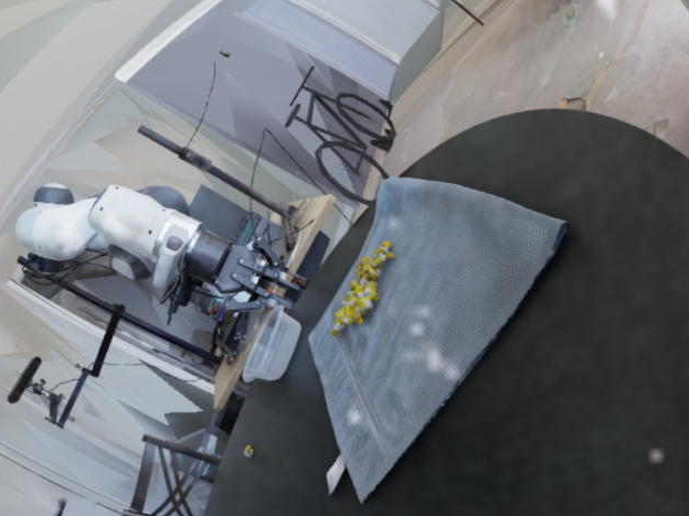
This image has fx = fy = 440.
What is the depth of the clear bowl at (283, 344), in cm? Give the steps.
Actual span ≈ 14.0 cm
Edges: (260, 379), (287, 315)
Apparent span = √((287 − 260)² + (379 − 315)²) = 69 px
Distance from the camera = focal length × actual span ÷ apparent span = 440 × 14.0 ÷ 69 = 89.3 cm
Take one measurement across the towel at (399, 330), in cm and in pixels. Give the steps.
Actual span ≈ 33.4 cm
Edges: (335, 437), (483, 191)
Apparent span = √((483 − 335)² + (437 − 191)²) = 287 px
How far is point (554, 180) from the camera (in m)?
0.37
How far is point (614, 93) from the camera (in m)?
1.34
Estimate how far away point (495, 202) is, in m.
0.43
